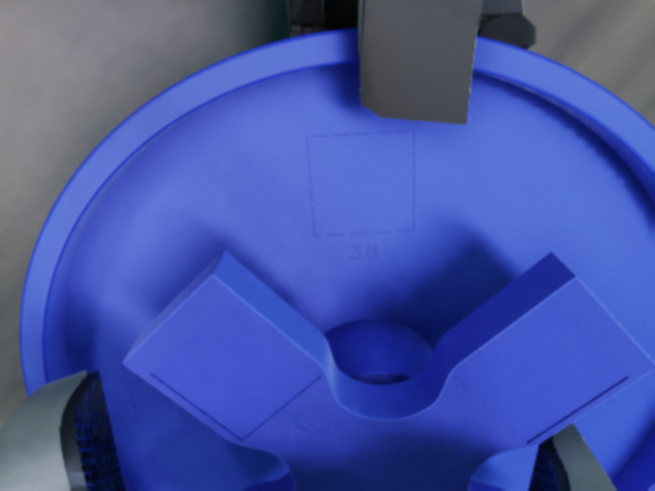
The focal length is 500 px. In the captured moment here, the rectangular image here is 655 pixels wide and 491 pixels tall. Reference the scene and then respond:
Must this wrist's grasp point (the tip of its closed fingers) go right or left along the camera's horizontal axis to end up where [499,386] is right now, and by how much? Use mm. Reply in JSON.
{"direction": "right", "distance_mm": 37}

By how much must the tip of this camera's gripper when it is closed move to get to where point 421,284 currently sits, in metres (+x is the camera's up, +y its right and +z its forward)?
(0.033, 0.027, 0.002)

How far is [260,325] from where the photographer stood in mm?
101

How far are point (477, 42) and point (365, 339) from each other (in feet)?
0.259

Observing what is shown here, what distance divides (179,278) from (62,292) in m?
0.033

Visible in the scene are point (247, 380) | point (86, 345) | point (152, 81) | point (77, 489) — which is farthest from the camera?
point (152, 81)

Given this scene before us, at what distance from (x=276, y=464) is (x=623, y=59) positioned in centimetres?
25.3

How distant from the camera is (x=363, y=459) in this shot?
0.114 metres

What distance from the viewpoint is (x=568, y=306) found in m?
0.098

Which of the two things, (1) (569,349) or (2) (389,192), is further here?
(2) (389,192)

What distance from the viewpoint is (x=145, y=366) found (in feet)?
0.344

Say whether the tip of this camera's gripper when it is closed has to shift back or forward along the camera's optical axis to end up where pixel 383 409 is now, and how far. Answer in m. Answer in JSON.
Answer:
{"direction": "back", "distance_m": 0.028}

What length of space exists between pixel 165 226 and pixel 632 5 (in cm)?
25.0

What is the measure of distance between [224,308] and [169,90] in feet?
0.167

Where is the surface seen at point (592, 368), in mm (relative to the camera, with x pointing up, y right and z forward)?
(-26, 56, 104)

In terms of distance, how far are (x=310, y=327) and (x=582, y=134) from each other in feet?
0.274

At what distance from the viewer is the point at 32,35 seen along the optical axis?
0.188 m

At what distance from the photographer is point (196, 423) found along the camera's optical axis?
0.163 meters

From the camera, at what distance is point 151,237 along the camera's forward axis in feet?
0.451

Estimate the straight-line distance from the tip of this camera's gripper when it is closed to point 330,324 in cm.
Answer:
2.2

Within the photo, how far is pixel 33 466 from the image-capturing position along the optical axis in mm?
84

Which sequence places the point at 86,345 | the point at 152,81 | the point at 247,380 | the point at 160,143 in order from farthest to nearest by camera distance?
the point at 152,81 → the point at 86,345 → the point at 160,143 → the point at 247,380

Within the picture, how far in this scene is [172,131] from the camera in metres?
0.126

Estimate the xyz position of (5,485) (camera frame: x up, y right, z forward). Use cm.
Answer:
(-4.0, -5.3, 8.2)

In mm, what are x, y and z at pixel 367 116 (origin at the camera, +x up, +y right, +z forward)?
(32, 10, 124)

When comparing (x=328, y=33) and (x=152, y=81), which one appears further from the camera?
(x=152, y=81)

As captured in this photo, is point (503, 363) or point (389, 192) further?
point (389, 192)
